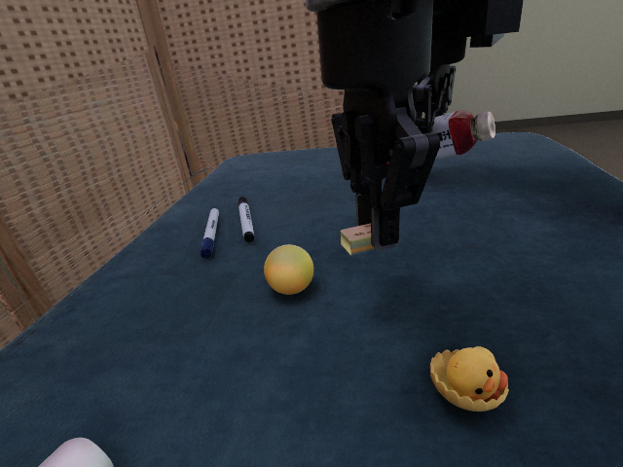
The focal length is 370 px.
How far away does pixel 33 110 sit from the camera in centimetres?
67.3

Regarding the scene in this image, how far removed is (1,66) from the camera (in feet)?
2.038

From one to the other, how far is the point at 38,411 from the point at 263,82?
0.810 m

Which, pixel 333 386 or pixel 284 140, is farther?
pixel 284 140

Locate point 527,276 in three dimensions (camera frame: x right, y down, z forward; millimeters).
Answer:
(207, 42, 355)

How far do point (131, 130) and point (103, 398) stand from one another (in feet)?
2.425

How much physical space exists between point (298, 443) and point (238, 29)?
0.893 metres

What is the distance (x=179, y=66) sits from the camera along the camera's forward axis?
3.077 feet

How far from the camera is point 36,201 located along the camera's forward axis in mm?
688

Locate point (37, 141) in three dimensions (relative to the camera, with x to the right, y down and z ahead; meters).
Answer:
(-0.504, -0.169, 0.681)

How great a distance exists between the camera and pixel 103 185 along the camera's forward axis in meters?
0.817

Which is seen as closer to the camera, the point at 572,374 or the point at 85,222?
the point at 572,374

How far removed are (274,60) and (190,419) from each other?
82.3cm

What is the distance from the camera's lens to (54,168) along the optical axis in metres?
0.712

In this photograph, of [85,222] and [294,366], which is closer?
[294,366]

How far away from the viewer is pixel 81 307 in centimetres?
40.2

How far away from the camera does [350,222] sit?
508 millimetres
